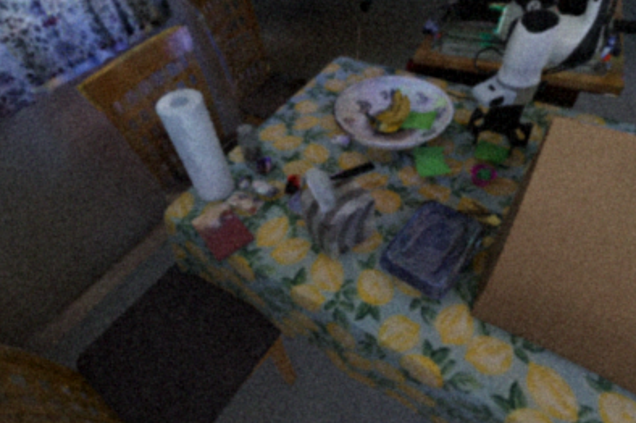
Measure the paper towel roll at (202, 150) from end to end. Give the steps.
Real span ≈ 28.4 cm
Opposite edges: (173, 92), (225, 196)
Apparent span = √((225 - 173)² + (196 - 92)²) = 116 px
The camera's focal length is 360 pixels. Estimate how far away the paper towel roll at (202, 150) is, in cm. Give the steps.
Depth = focal length · real span / apparent span = 360 · 28.4 / 116 = 88.1 cm
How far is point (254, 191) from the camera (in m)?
0.964
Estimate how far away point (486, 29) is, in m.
1.307
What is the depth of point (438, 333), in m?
0.695
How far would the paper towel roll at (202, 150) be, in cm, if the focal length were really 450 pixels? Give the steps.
Depth = focal length · real span / apparent span = 450 · 28.4 / 116 = 110.2 cm
